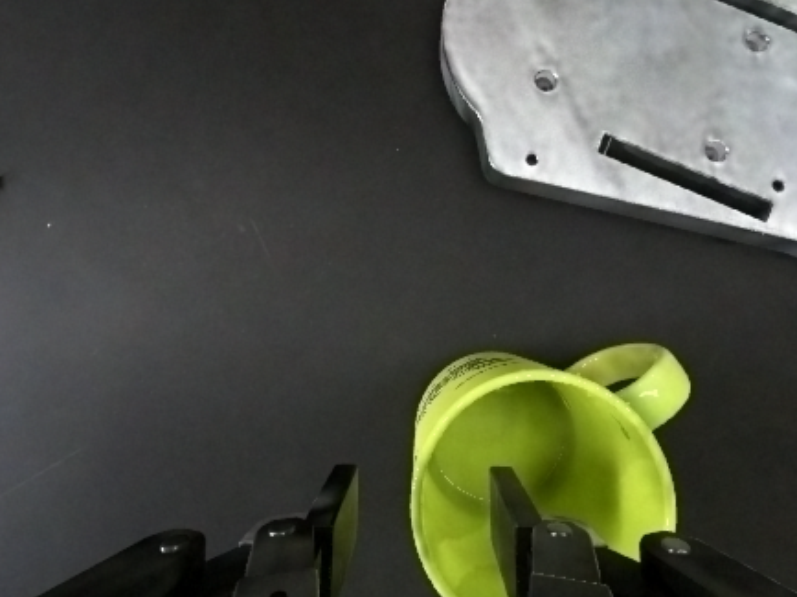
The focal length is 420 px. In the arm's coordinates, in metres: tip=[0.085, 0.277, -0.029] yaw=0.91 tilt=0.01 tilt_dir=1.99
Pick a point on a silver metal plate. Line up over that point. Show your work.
Silver metal plate: pixel (746, 90)
Where the gripper would land: (422, 486)
Offset right in the image ≈ 0.180 m
Offset up in the image ≈ 0.179 m
Image right, in the arm's axes = (cos(yaw), sin(yaw)) = (cos(0.91), sin(0.91)) = (0.614, 0.790)
Image up, in the arm's axes = (-sin(yaw), cos(yaw)) = (-0.790, 0.614)
Move = offset right · image right + offset up · image up = 0.180 · (0.614, 0.790) + 0.179 · (-0.790, 0.614) = (-0.031, 0.252) m
Goal = tip + move = (0.085, 0.277) + (-0.031, 0.252) = (0.054, 0.529) m
Length of the move = √((-0.031)² + 0.252²) = 0.254 m
Lined up before the move (within 0.02 m)? 0.254 ≥ 0.02, so no
